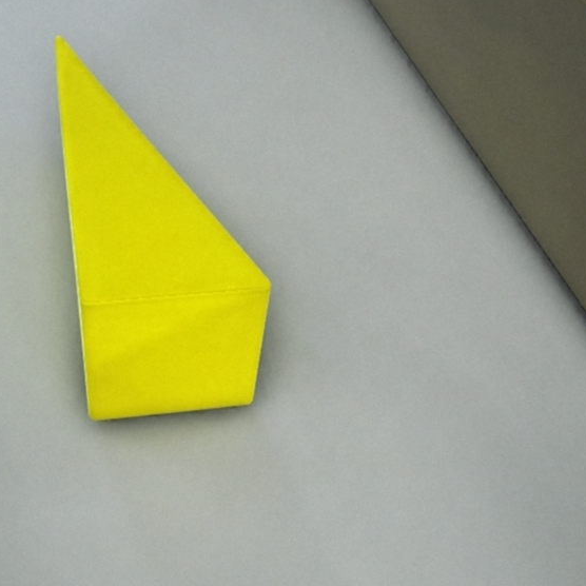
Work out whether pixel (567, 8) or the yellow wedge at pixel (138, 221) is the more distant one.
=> Looks like pixel (567, 8).
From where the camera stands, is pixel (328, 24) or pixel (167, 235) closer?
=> Pretty sure it's pixel (167, 235).
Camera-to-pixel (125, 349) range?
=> Roughly 0.130 metres from the viewpoint.
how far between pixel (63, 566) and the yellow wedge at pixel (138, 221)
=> It comes to 0.048 metres.
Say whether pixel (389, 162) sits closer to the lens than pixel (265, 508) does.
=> nope
